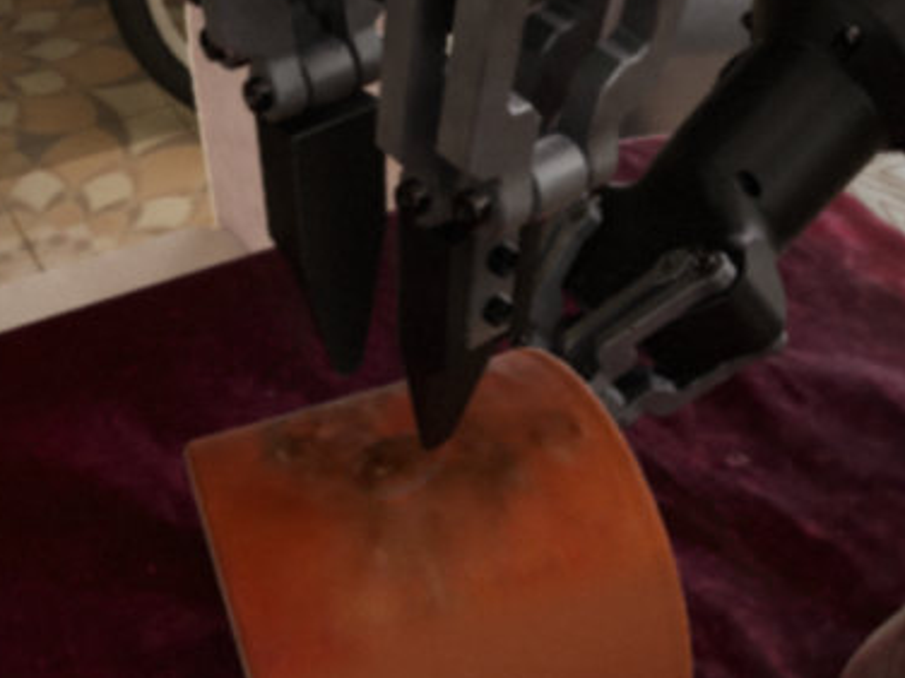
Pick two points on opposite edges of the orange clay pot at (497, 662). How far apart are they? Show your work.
Physical size ≈ 9.6 cm
Edge pixels: (241, 662), (669, 539)
Size in the image = √((669 - 241)² + (662 - 539)²) = 445 px
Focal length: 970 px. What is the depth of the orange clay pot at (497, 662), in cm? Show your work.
Depth = focal length × physical size / size in the image = 970 × 9.6 / 445 = 20.9 cm
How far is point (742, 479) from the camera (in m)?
0.362
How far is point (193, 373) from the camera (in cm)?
39.6
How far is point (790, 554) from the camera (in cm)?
33.9
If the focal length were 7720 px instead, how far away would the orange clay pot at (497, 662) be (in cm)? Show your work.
Depth = focal length × physical size / size in the image = 7720 × 9.6 / 445 = 166.5 cm
